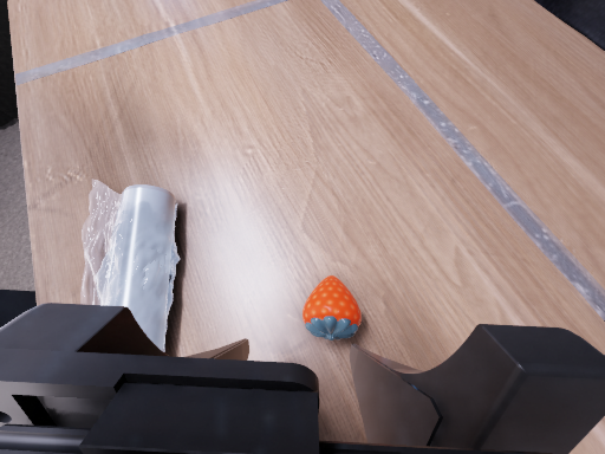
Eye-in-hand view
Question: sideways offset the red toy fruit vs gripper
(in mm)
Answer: right: 26 millimeters

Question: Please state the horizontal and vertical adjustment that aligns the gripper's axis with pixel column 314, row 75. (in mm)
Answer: right: 11 millimeters / up: 189 millimeters

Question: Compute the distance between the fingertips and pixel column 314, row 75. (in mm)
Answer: 319 millimeters

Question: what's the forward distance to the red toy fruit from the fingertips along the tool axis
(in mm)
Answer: 30 millimeters

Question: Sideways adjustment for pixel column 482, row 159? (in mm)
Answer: right: 199 millimeters

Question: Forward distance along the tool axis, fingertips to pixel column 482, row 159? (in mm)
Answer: 170 millimeters

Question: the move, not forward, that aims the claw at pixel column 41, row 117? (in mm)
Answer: left: 329 millimeters / up: 138 millimeters

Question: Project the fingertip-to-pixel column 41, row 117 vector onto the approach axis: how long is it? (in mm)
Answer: 207 millimeters

